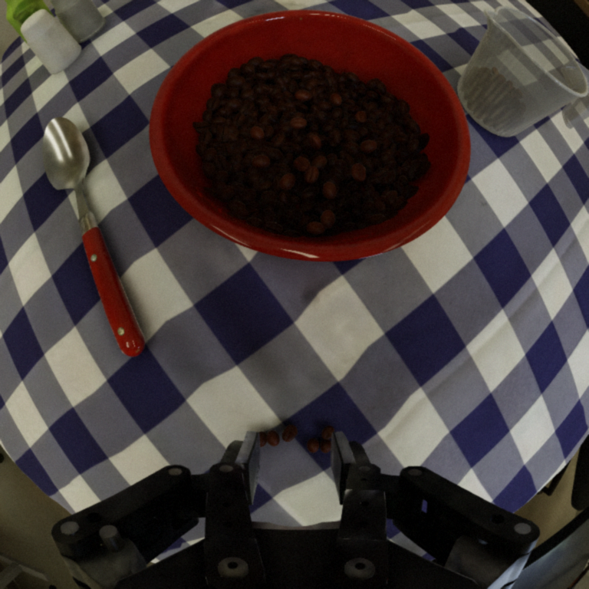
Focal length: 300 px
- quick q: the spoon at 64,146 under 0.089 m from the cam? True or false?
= False
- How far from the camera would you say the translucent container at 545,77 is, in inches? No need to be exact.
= 4
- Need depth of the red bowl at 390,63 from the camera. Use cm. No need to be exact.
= 14
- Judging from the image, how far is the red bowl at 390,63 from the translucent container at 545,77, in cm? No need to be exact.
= 10
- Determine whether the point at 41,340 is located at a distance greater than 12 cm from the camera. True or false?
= True
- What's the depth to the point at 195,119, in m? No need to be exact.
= 0.15
